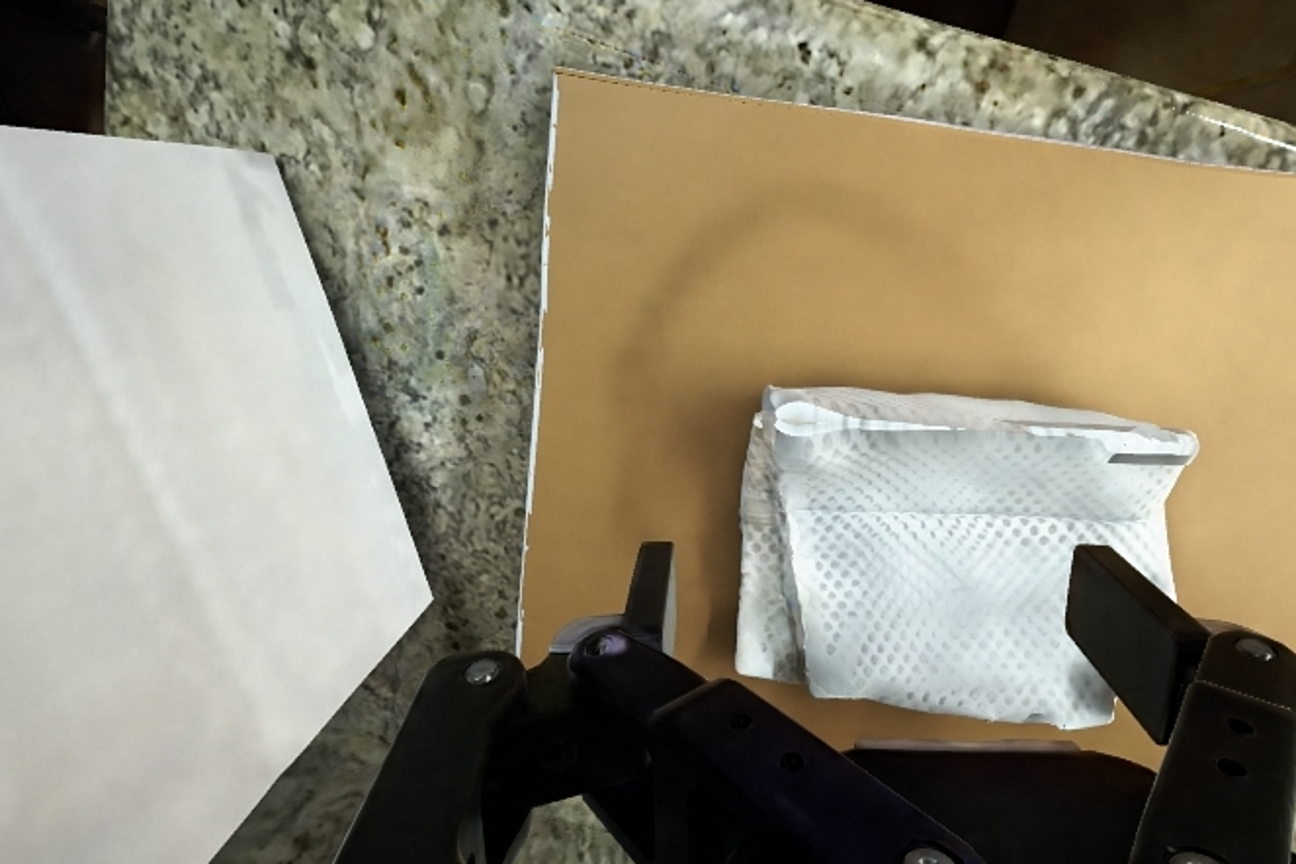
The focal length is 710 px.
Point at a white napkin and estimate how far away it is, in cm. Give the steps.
Pixel: (917, 544)
Edge pixels: (937, 713), (979, 399)
Size in the image = sqrt((979 - 937)**2 + (713 - 399)**2) = 317 px
Physical size ~ 14.1 cm
Depth = focal length * physical size / size in the image = 710 * 14.1 / 317 = 31.6 cm
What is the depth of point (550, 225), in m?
0.305
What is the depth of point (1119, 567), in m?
0.140
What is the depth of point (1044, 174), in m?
0.293
